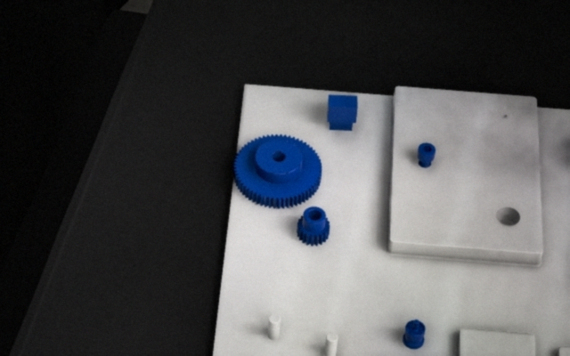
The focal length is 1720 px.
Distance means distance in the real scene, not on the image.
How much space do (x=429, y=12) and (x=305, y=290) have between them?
30.3 cm

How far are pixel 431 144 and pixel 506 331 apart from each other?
15.5 centimetres

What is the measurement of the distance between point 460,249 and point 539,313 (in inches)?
2.73

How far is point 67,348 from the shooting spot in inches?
44.38

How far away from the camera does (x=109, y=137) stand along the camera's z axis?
125.3 cm

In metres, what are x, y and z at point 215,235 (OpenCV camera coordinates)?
(-0.048, 0.040, 1.196)

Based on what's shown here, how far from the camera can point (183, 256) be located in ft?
3.879

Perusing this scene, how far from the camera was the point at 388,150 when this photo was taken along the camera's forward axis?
1247mm

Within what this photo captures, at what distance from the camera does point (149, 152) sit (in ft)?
4.084

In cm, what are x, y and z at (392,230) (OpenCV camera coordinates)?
(7.4, 3.6, 118.0)

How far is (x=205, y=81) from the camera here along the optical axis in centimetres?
129.5

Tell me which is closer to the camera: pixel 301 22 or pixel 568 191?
pixel 568 191

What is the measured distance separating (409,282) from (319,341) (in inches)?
3.16

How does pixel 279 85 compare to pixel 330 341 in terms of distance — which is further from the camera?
pixel 279 85

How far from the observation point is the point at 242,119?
1262mm

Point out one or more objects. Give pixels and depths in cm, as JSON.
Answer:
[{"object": "large blue disc", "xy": [262, 174], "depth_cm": 120.8}, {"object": "small blue gear", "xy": [319, 230], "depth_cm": 117.9}, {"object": "small blue cylinder", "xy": [417, 336], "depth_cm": 112.1}, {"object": "blue block", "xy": [338, 117], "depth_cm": 124.6}]

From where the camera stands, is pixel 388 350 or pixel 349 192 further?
pixel 349 192

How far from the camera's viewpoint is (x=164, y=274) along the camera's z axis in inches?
46.12
